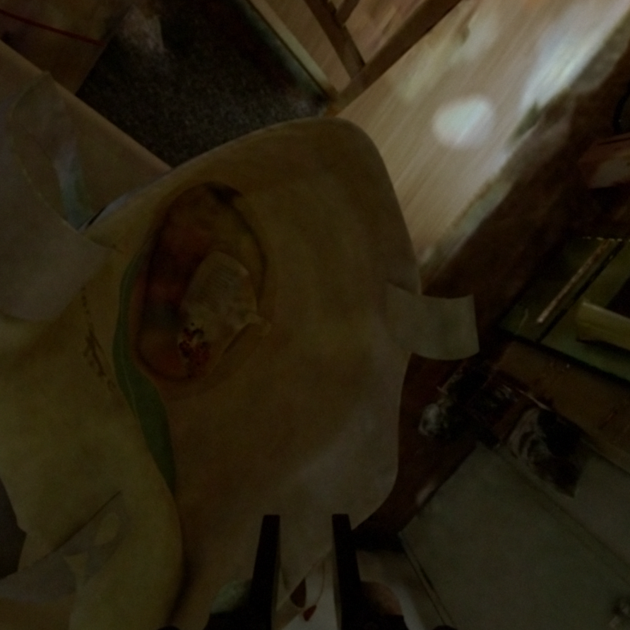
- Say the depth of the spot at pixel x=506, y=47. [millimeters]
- Around 1213 mm.
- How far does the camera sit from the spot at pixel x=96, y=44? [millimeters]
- Maybe 790 mm.
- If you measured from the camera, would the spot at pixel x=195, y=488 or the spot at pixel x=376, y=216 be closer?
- The spot at pixel x=376, y=216 is nearer the lens.
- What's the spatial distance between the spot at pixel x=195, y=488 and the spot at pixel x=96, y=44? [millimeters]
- Estimated: 1265 mm.
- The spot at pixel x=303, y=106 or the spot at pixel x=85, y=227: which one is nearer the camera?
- Going with the spot at pixel x=85, y=227.
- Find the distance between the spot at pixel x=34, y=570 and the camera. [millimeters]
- Around 127 mm.
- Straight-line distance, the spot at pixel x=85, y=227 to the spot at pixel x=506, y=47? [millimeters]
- It comes to 1848 mm.
